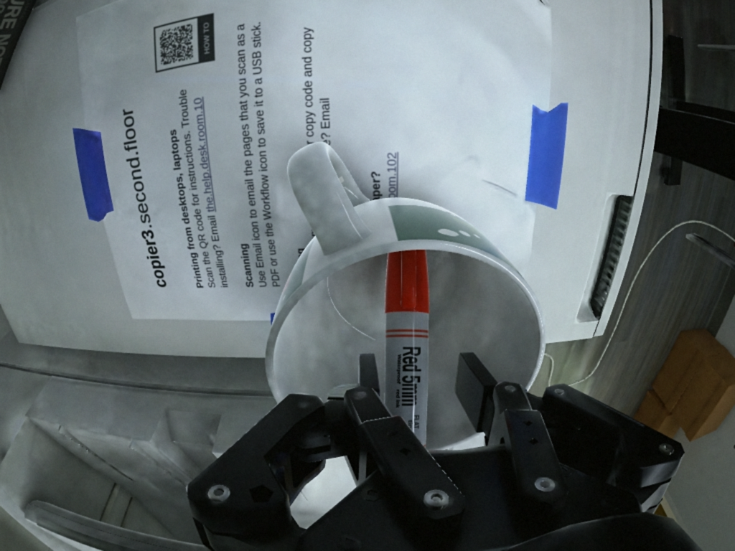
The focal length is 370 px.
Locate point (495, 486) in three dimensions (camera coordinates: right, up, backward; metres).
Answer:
(0.032, -0.052, -0.076)

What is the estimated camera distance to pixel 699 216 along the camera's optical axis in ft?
4.11

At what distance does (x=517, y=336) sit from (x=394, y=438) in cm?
10.2

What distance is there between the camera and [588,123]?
181 mm

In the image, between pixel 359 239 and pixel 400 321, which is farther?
pixel 400 321

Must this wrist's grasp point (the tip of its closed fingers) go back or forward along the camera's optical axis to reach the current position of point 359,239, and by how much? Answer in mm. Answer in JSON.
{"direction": "back", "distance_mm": 43}

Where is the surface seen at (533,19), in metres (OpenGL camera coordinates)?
(0.091, 0.141, -0.152)

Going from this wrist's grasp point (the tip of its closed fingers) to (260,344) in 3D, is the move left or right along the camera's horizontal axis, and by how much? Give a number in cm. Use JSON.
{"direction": "left", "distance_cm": 9.8}

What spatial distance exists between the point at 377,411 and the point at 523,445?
0.150 ft

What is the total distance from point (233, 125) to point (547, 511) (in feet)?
0.68

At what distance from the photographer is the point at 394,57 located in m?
0.17

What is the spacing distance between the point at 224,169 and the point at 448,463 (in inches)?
7.11

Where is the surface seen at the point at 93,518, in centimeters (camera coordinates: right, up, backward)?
(-28.4, -25.2, -24.4)

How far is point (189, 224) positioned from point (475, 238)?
165 mm

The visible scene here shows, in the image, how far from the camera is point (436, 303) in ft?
0.74

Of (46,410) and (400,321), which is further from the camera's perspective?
(46,410)

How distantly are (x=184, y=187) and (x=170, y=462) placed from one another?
0.660ft

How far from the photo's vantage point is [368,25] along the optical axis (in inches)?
6.14

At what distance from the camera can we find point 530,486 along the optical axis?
0.07 meters

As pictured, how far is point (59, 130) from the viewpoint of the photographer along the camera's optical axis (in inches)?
6.49

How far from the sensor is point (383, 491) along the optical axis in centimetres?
7.7

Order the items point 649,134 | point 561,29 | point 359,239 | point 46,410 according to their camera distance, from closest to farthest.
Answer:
point 359,239
point 561,29
point 649,134
point 46,410

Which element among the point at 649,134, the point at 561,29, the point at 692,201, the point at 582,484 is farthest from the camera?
the point at 692,201

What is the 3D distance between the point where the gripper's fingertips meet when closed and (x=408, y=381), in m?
0.006

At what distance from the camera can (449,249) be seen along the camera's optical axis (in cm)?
11.9

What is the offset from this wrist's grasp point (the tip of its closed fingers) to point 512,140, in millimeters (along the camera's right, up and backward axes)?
(60, 122, -19)

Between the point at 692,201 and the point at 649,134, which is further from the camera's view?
the point at 692,201
